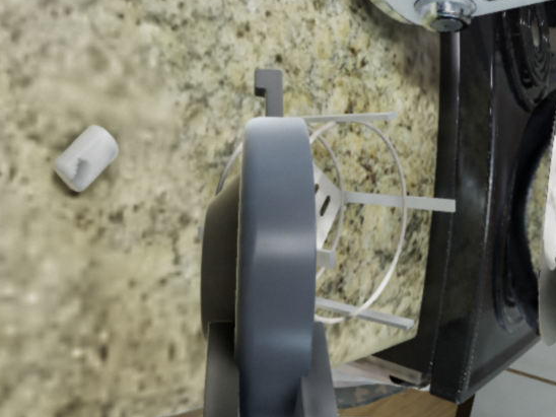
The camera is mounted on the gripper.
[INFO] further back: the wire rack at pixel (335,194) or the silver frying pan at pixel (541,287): The silver frying pan
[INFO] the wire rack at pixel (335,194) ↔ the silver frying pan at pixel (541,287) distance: 0.40 m
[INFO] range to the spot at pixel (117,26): 0.23 m
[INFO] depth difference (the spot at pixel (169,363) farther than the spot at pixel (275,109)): 0.12 m
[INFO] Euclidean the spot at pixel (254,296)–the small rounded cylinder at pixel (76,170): 0.15 m
